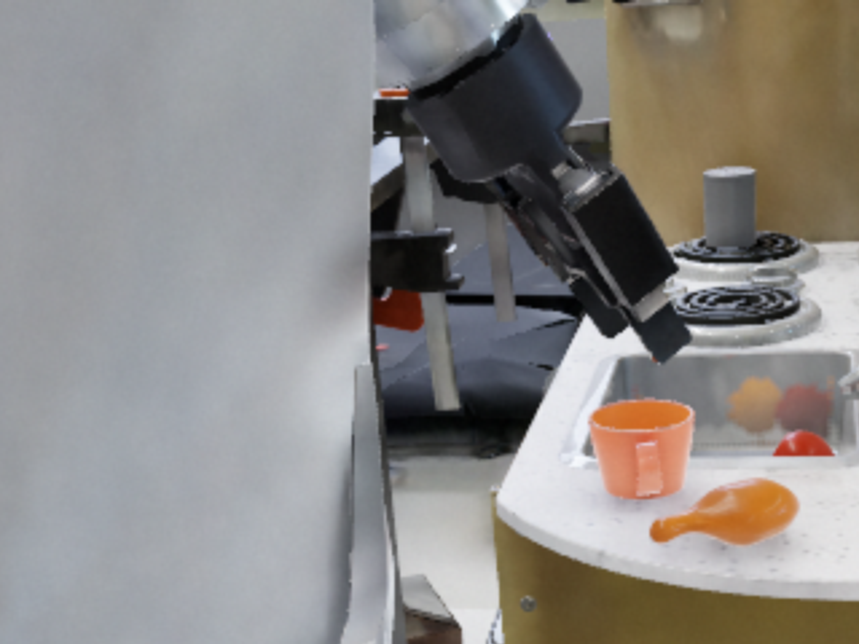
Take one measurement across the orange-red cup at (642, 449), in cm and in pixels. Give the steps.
Actual size ≈ 5.2 cm
Edge pixels: (593, 449), (689, 449)
Size in the image = 689 − 593 = 96 px
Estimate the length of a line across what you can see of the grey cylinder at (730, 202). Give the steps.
Actual size ≈ 6.9 cm
Edge pixels: (730, 166), (730, 249)
Size in the image = 249 − 166 = 83 px
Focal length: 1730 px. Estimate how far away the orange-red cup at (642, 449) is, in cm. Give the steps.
Distance from the camera = focal length × actual size ÷ size in the image = 1730 × 5.2 ÷ 96 = 93.7 cm
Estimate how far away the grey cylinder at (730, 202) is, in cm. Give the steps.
Distance from the camera = focal length × actual size ÷ size in the image = 1730 × 6.9 ÷ 83 = 143.8 cm
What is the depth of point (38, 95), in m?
0.491
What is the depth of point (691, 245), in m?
1.509
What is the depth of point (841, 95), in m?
1.491
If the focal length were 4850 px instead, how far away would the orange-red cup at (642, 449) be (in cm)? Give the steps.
Distance from the camera = focal length × actual size ÷ size in the image = 4850 × 5.2 ÷ 96 = 262.7 cm
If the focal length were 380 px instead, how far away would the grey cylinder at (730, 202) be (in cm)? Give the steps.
Distance from the camera = focal length × actual size ÷ size in the image = 380 × 6.9 ÷ 83 = 31.6 cm
